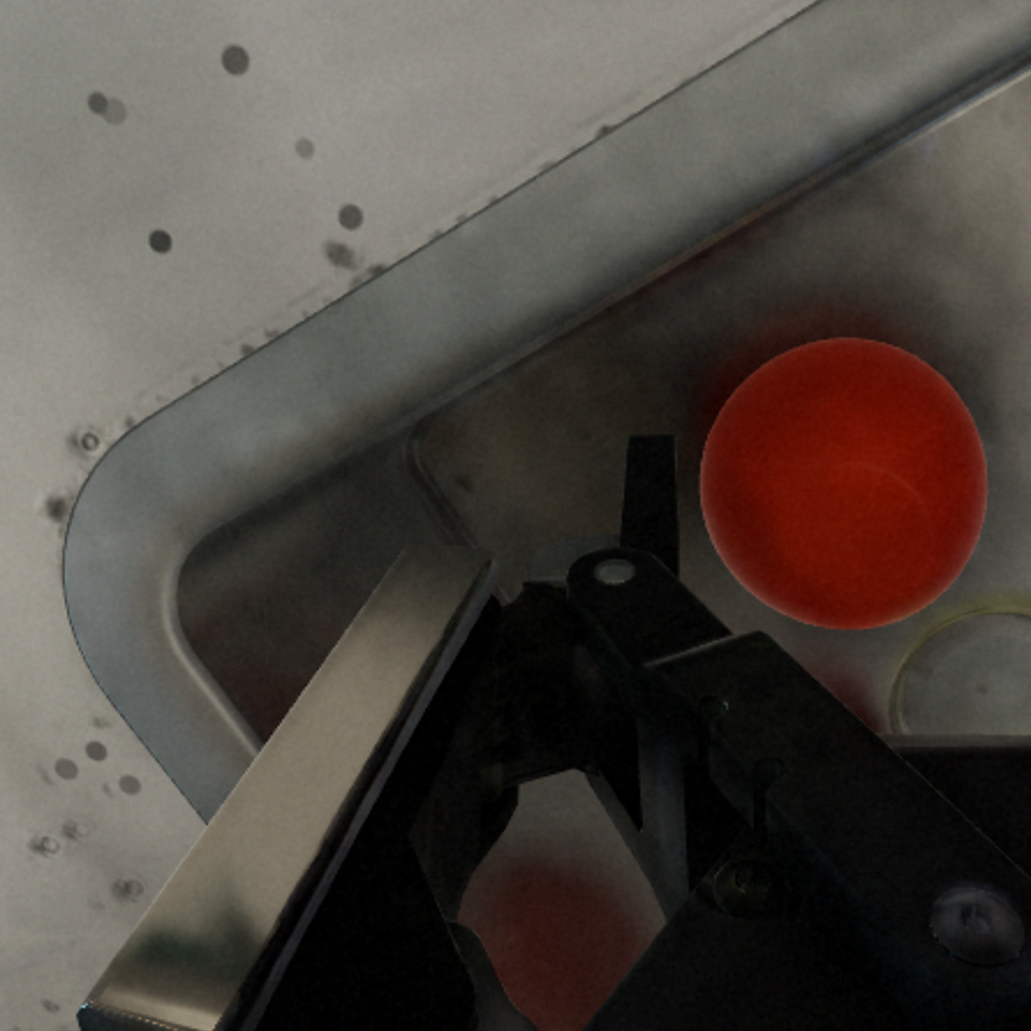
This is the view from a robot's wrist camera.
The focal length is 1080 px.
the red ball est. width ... 44 millimeters
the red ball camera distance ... 157 millimeters
